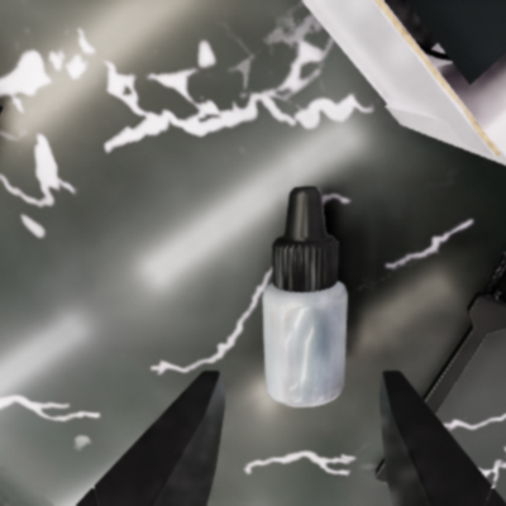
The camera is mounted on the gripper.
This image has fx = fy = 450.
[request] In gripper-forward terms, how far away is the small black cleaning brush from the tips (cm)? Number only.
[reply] 2.3
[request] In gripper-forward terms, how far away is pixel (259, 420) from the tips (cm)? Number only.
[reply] 1.9
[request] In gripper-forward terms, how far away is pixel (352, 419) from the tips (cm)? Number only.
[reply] 1.9
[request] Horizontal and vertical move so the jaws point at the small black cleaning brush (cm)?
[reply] right 4.9 and up 0.6
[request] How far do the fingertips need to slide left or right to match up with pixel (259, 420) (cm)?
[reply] left 1.4
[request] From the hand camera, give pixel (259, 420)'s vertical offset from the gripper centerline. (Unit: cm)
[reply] down 3.4
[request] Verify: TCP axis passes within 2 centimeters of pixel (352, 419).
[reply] no
